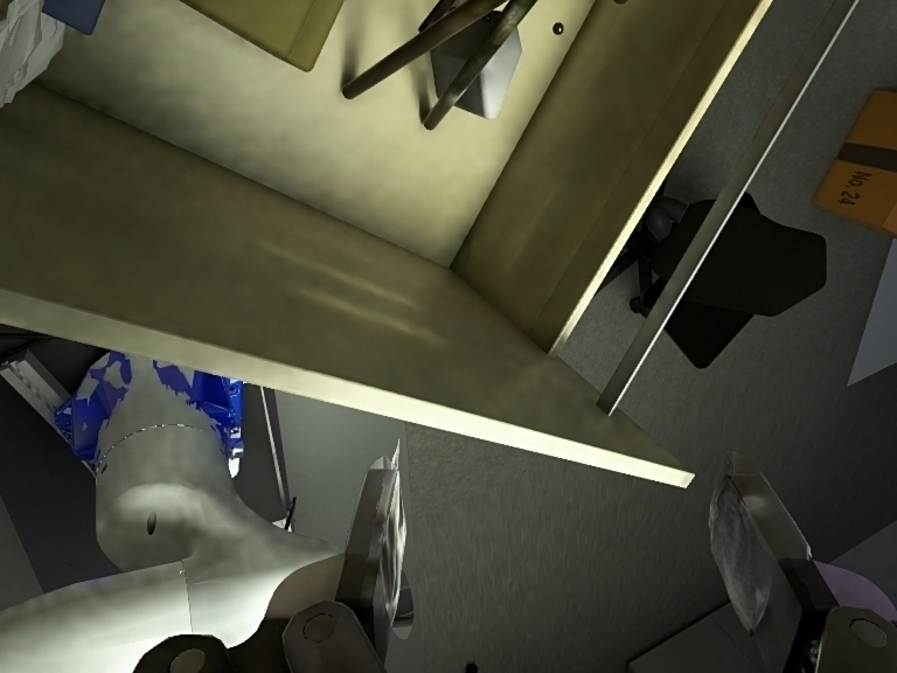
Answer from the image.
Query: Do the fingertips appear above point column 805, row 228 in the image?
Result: No
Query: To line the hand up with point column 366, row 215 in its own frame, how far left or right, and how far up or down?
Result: Left by 109 millimeters, down by 23 millimeters
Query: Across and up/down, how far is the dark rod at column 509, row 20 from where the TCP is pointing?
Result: Left by 6 millimeters, up by 108 millimeters
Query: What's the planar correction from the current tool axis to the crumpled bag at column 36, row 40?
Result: Left by 171 millimeters, up by 99 millimeters
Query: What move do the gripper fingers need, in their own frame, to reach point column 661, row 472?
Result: Right by 72 millimeters, down by 98 millimeters, forward by 121 millimeters
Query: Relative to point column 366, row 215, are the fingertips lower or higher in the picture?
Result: Lower
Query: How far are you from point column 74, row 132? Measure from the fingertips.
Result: Approx. 284 millimeters
